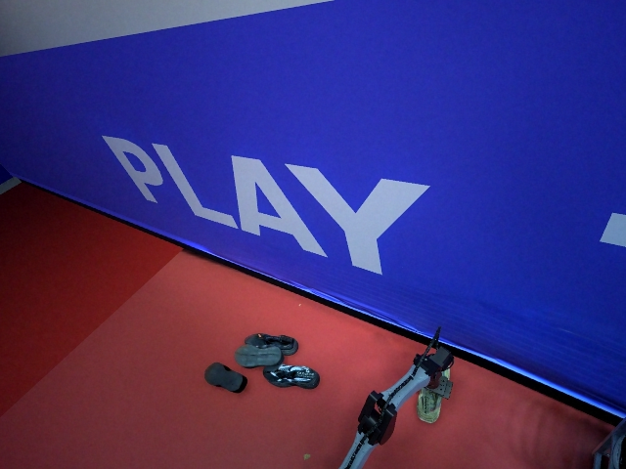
Query: Straight-line distance, the upturned dark shoe @ [216, 378] to the grey shoe rack @ [601, 449]? Answer in a sentence.
Result: A string stretched from the upturned dark shoe @ [216, 378] to the grey shoe rack @ [601, 449] would measure 1.40 m.
Query: Which one is less deep in the scene, the grey shoe rack @ [601, 449] or the surface at [76, 409]? Answer in a sentence.
Result: Between the grey shoe rack @ [601, 449] and the surface at [76, 409], the one that comes first in depth is the grey shoe rack @ [601, 449].
Query: depth check: the upturned dark shoe @ [216, 378] vs the surface at [435, 364], which is farther
Answer in a sentence.
Result: Of the upturned dark shoe @ [216, 378] and the surface at [435, 364], the camera is farther from the upturned dark shoe @ [216, 378].
Query: How far away does the surface at [250, 401] sit from the point where this was shot? Answer in a sentence.
Result: Looking through the camera, the surface at [250, 401] is about 1.48 m away.
